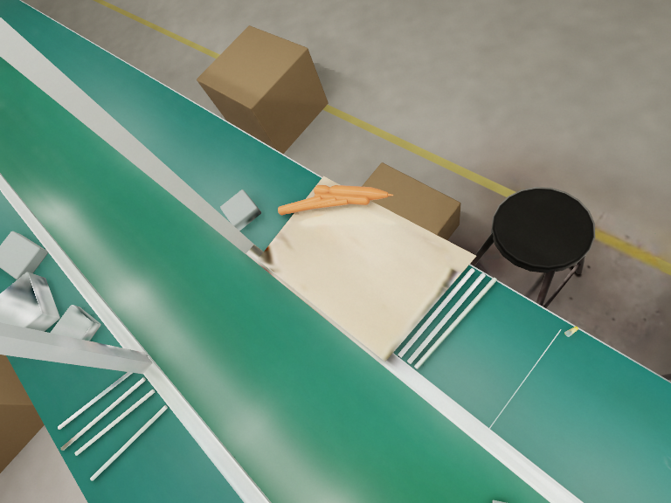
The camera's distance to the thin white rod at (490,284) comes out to 91.6 cm.
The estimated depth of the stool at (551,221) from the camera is 120.2 cm.
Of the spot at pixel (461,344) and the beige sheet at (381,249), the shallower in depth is the spot at pixel (461,344).
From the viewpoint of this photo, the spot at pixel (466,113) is 207.8 cm away.
